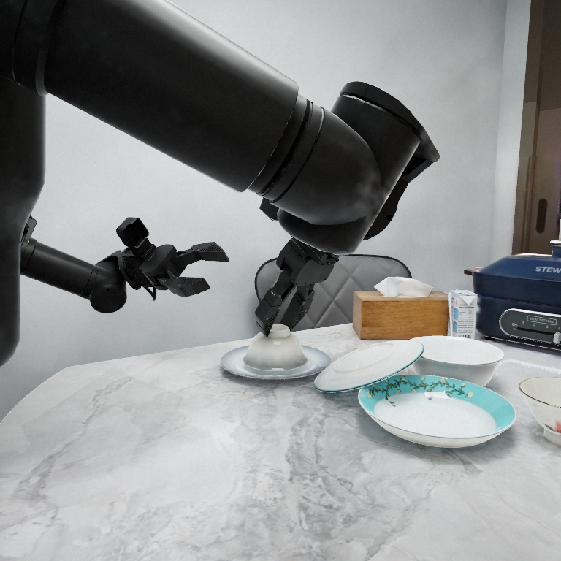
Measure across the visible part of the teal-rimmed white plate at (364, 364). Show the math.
Real size ~ 18.6 cm
Edge pixels: (314, 383), (424, 346)
Apparent size = sqrt((424 - 314)**2 + (383 - 346)**2) = 116 px
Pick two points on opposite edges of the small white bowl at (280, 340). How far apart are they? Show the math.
Real size ~ 10.3 cm
Edge pixels: (247, 365), (298, 340)
Apparent size = sqrt((298 - 247)**2 + (365 - 340)**2) = 57 px
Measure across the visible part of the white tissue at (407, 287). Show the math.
Real size ~ 13.3 cm
Edge pixels: (374, 286), (433, 288)
Apparent size = sqrt((433 - 374)**2 + (288 - 286)**2) = 59 px
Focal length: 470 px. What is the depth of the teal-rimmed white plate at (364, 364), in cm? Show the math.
Distance from the camera = focal length * real size / apparent size = 470 * 18.6 / 116 = 75.4 cm
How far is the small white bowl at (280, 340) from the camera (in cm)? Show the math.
Distance from the camera = focal length * real size / apparent size = 470 * 10.3 / 57 = 84.9 cm
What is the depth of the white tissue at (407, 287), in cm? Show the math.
Distance from the camera = focal length * real size / apparent size = 470 * 13.3 / 59 = 105.9 cm
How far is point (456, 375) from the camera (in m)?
0.733
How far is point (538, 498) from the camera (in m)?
0.488
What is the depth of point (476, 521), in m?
0.453
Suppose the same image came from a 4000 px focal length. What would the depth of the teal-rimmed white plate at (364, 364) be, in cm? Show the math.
Distance from the camera = focal length * real size / apparent size = 4000 * 18.6 / 116 = 641.4 cm
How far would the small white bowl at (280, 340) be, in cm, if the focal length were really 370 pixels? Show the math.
Distance from the camera = focal length * real size / apparent size = 370 * 10.3 / 57 = 66.9 cm
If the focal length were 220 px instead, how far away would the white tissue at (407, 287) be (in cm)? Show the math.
Distance from the camera = focal length * real size / apparent size = 220 * 13.3 / 59 = 49.6 cm
